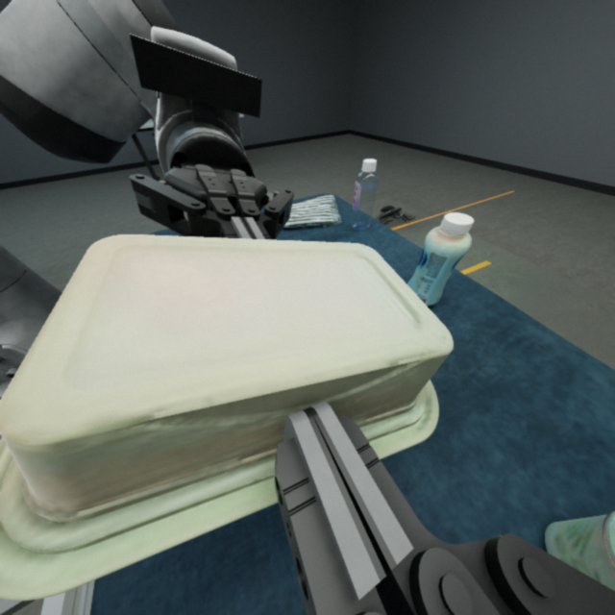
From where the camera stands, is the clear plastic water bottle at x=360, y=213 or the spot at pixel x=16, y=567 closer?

the spot at pixel x=16, y=567

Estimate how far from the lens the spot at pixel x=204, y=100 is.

about 0.175 m

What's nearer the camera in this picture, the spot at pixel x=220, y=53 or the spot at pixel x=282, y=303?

the spot at pixel x=282, y=303

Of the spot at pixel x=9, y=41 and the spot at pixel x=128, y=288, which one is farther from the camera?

the spot at pixel x=9, y=41

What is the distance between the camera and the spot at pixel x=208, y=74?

about 0.166 m

